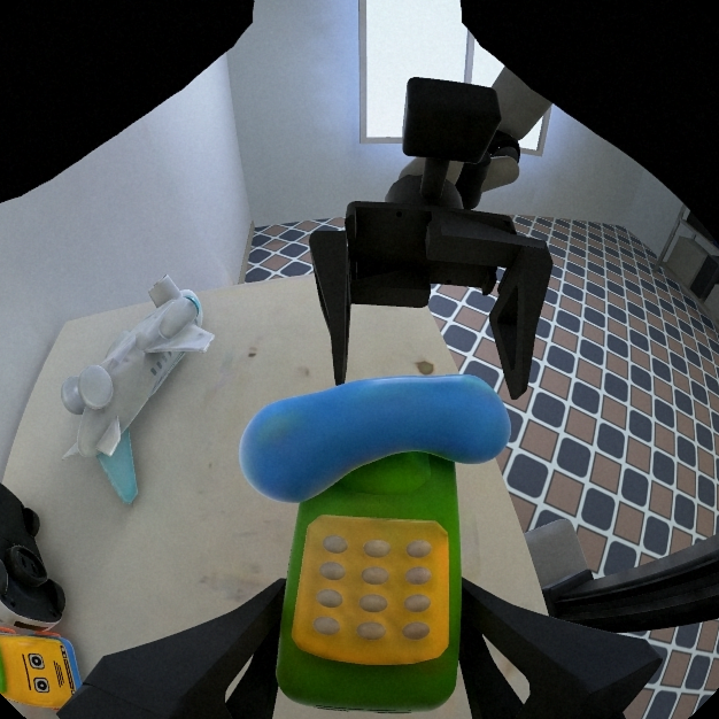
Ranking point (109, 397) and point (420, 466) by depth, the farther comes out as point (109, 397).
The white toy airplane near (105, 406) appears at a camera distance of 20.3 centimetres.
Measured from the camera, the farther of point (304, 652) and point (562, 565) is point (562, 565).
